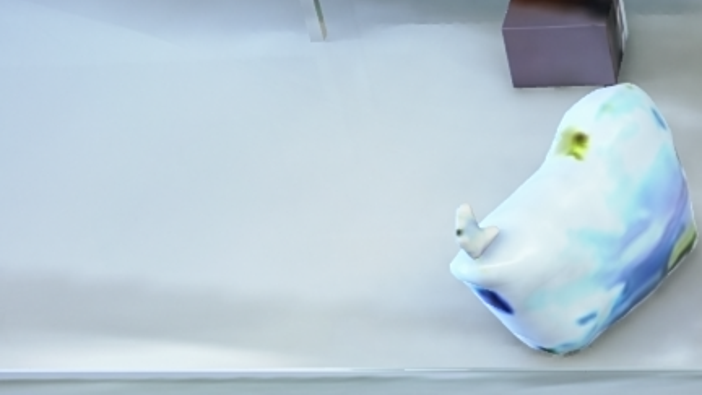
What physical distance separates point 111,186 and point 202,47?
0.223 meters

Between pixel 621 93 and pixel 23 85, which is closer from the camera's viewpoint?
pixel 621 93

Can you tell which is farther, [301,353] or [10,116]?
[10,116]

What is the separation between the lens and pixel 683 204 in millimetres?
1913

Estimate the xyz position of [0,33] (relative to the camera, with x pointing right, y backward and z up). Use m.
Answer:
(-0.366, -2.457, 0.172)

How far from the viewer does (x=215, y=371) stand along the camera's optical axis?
1.960 meters

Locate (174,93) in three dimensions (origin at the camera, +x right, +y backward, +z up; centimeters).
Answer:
(-17.3, -230.0, 10.3)

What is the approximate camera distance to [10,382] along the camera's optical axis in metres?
2.025

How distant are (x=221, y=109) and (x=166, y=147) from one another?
0.070m

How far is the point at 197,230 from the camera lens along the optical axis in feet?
6.945

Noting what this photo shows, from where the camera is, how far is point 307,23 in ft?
7.571

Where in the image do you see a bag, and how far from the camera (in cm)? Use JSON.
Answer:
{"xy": [551, 270], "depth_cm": 182.8}

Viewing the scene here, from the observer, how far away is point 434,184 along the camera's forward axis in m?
2.096

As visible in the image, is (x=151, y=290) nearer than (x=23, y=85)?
Yes

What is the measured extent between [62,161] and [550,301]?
604mm

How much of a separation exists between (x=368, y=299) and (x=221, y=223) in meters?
0.195

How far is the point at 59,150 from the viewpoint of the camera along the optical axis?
2.263m

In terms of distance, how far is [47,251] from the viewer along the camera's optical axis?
2139 millimetres
